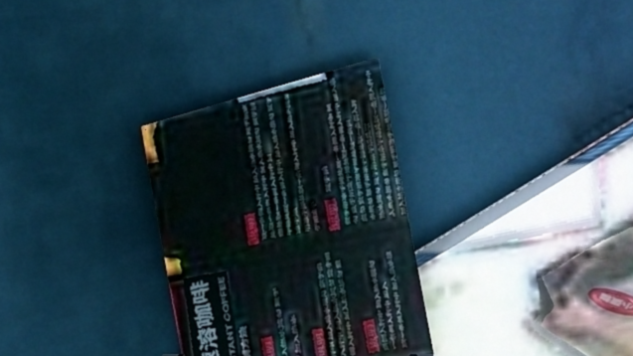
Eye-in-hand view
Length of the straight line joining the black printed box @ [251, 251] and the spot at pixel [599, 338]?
16.3cm

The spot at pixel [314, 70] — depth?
31.6cm

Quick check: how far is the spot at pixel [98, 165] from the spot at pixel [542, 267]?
22.1cm

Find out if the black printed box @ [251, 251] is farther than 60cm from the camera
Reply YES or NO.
NO

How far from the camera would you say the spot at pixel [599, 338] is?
30.2cm

